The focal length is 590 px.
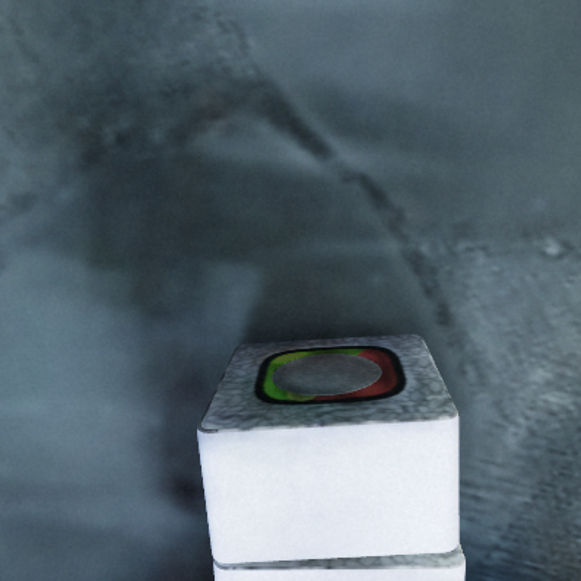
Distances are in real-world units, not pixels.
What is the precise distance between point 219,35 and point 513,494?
10.8 cm

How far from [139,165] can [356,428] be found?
0.063 meters

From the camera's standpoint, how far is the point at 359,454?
0.081 m

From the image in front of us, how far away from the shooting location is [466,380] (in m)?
0.117

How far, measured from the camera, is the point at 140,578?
13.3 centimetres

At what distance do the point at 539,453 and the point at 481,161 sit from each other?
0.202 ft

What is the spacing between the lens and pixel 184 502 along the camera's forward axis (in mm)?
127

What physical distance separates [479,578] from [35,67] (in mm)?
136

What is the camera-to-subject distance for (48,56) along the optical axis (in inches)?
4.18

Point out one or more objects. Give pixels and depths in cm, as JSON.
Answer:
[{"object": "white block", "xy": [380, 409], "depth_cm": 8.4}]

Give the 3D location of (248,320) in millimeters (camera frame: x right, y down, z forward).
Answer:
(-8, 6, 116)

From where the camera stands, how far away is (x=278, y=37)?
0.339 ft

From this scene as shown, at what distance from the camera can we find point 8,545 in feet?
0.433

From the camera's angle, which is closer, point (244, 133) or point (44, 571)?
point (244, 133)

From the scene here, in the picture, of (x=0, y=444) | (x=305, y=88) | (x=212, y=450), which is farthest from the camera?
(x=0, y=444)

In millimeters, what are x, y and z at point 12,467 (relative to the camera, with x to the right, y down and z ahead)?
(-58, 37, 127)

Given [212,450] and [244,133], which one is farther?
[244,133]

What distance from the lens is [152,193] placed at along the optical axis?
0.111m
